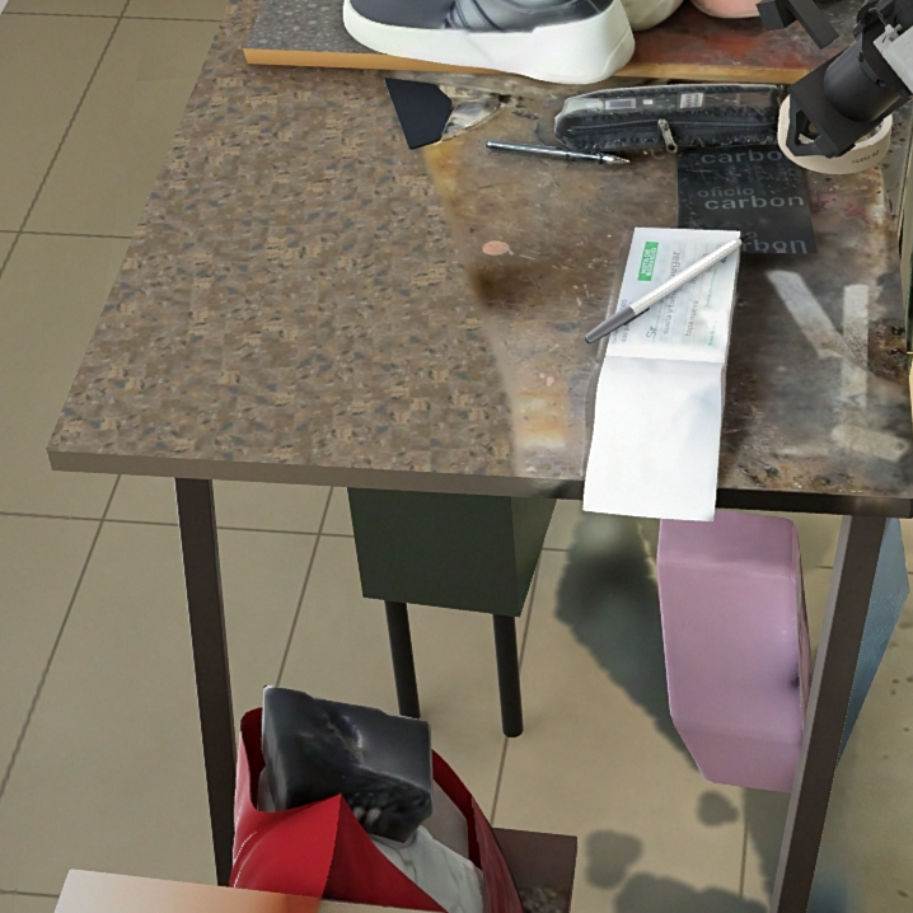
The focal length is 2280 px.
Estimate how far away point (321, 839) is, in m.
1.927
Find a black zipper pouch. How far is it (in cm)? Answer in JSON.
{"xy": [701, 122], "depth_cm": 202.3}
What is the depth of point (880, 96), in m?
1.801
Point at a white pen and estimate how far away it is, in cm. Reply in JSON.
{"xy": [641, 303], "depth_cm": 185.7}
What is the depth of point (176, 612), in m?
3.178
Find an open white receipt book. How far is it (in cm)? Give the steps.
Location: (677, 457)
Endpoints: (601, 372), (725, 384)
Span in pixels = √((725 - 601)² + (384 - 372)²) = 125 px
True span ≈ 9.9 cm
Distance from the camera = focal length · true span / span in pixels = 2280 · 9.9 / 125 = 180.6 cm
